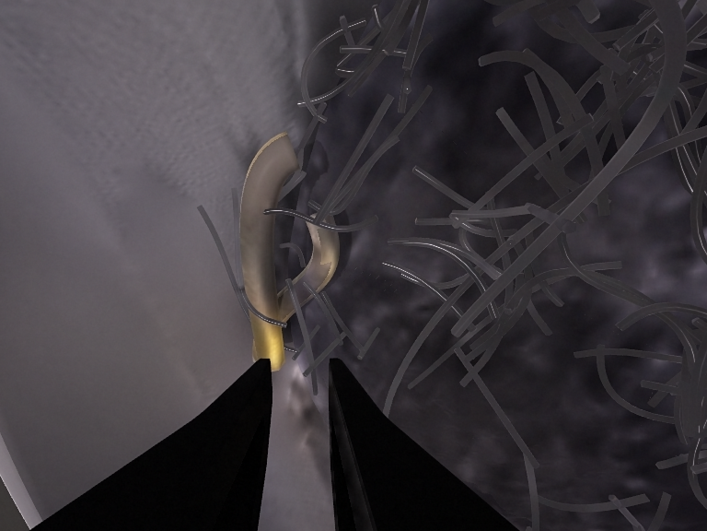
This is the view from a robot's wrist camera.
Q1. What's the distance from my viewpoint to the curved yellow-beige tubes at <257, 277>? Report lengths in m. Roughly is fine.
A1. Estimated at 0.11 m.

Q2. hey which is further back, the point at <385, 357> or the point at <469, 298>
A2. I'd go with the point at <385, 357>.

Q3. How far is the point at <678, 158> from me, looking through this camera? Report lengths in m. Roughly is fine.
A3. Estimated at 0.09 m.

Q4. Depth to the point at <99, 340>, please. Report lengths in m. Roughly is fine.
A4. Maybe 0.09 m.

